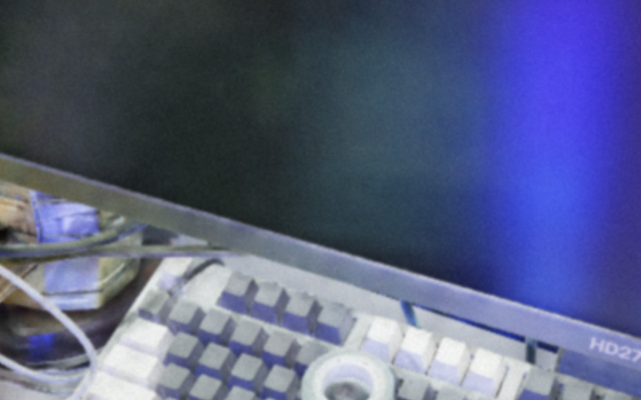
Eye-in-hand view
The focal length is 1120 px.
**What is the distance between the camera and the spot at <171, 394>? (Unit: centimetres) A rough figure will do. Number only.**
57

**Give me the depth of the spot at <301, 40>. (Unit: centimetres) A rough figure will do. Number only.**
39

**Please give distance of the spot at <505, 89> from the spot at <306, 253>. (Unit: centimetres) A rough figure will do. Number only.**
12

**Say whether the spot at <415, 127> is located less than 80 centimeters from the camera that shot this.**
yes

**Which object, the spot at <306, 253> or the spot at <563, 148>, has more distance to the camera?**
spot at <306, 253>

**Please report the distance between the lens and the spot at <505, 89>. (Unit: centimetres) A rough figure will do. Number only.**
37

